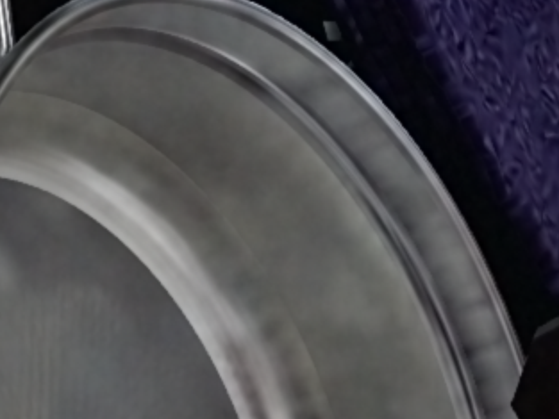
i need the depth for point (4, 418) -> 47.3 centimeters.
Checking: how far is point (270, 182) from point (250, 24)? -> 2.6 centimeters.
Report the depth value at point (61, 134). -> 48.8 centimeters.
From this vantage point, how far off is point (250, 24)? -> 47.4 centimeters.
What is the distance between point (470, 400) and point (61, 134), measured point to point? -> 5.3 centimeters.
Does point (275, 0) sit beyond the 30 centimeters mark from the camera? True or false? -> True.
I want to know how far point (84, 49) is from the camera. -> 46.7 centimeters.
